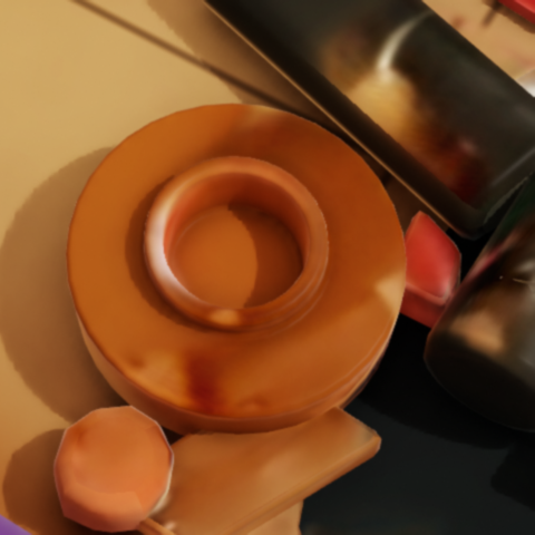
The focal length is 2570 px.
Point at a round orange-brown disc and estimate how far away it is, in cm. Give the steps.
Pixel: (253, 249)
Edge pixels: (74, 308), (401, 227)
Size in pixels = √((401 - 74)² + (308 - 227)²) = 337 px
Actual size ≈ 14.9 cm
Depth = focal length × actual size / size in pixels = 2570 × 14.9 / 337 = 113.6 cm
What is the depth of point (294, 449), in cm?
112.5
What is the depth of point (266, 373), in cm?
111.0
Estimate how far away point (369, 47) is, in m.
1.18
